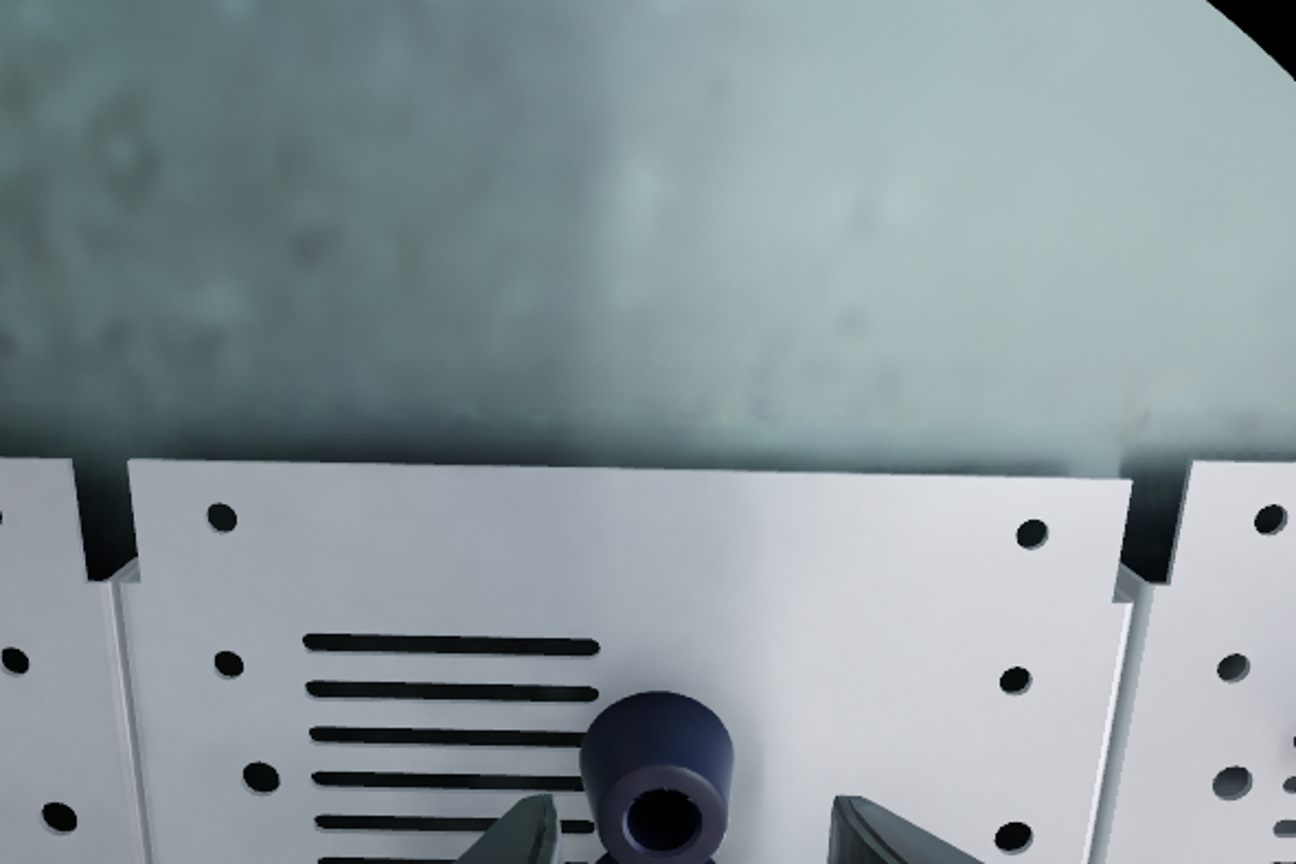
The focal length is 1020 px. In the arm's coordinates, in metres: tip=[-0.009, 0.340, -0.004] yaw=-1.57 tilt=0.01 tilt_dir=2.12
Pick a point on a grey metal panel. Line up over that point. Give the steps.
Grey metal panel: pixel (906, 619)
Going straight down, the gripper lands at: (676, 763)
Error right in the image ~ 0.026 m
Error up in the image ~ 0.016 m
Image right, in the arm's axes = (cos(yaw), sin(yaw)) = (cos(-1.57), sin(-1.57)) = (0.001, -1.000)
Image up, in the arm's axes = (-sin(yaw), cos(yaw)) = (1.000, 0.001)
Move = error right * image right + error up * image up = 0.026 * (0.001, -1.000) + 0.016 * (1.000, 0.001) = (0.016, -0.026) m
Goal = tip + move = (-0.009, 0.340) + (0.016, -0.026) = (0.007, 0.314) m
Length of the move = sqrt(0.016**2 + (-0.026)**2) = 0.031 m
Lined up before the move (within 0.02 m)? 0.031 >= 0.02, so no
